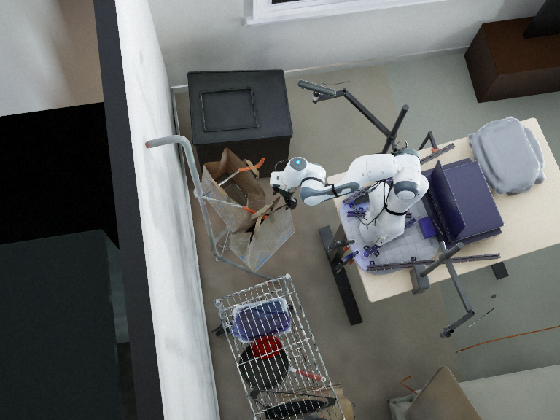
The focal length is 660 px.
How far does the spot at [253, 19] lie from the point of view of this shot? No need to be exact.
393cm

If I drew a straight line from the dark navy box at [469, 188] to the black clothes hanger at [332, 400], how long would it be? No need to be exact.
124cm

Tell me the distance between the brown paper bag at [253, 243] and the wire rack at [224, 324]. No need to be exact.
105cm

Estimate the camera's range to the brown paper bag at [253, 243]. No need to be exact.
303cm

I want to know how far the dark navy box at [469, 188] is from the camera. No need to be exact.
329cm

